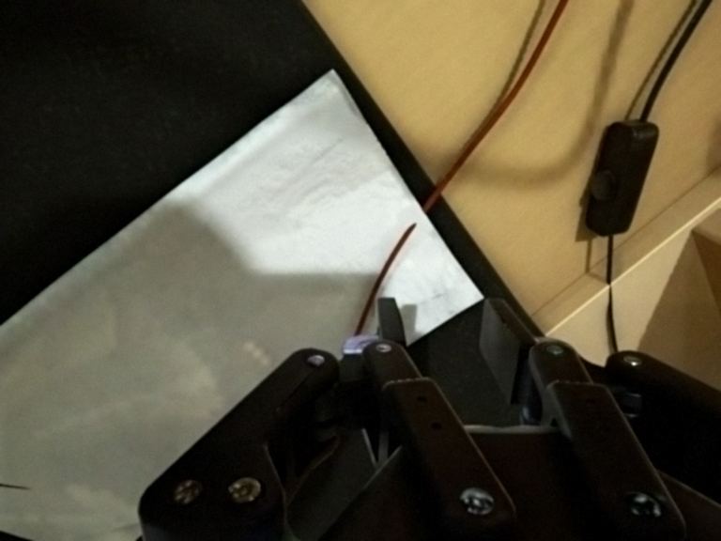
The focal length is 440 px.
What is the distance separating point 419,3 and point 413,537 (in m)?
0.18

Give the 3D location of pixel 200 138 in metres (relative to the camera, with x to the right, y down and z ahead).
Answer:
(-0.062, -0.051, 0.173)

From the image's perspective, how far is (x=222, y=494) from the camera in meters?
0.07

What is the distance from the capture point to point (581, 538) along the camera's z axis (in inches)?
2.76

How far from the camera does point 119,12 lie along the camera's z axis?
0.480 feet

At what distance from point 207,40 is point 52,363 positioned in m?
0.16

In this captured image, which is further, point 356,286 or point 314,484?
point 314,484

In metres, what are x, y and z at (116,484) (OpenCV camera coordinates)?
(-0.135, 0.119, 0.247)

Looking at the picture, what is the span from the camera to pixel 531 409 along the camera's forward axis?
12.7 cm

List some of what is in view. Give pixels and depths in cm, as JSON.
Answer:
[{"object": "black desk lamp cord", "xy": [682, 40], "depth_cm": 20.0}, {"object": "thin red cable", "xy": [556, 13], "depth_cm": 17.2}, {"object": "black cord switch", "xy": [623, 155], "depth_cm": 21.6}]

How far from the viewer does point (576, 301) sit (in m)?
0.27

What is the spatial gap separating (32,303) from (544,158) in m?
0.24

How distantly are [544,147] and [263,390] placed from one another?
0.19 meters

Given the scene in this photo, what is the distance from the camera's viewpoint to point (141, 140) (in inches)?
6.61

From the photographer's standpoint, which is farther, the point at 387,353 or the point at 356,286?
the point at 356,286

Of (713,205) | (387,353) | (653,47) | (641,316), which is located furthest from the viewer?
(641,316)

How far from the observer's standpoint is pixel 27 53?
145mm

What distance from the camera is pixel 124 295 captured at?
19.0cm
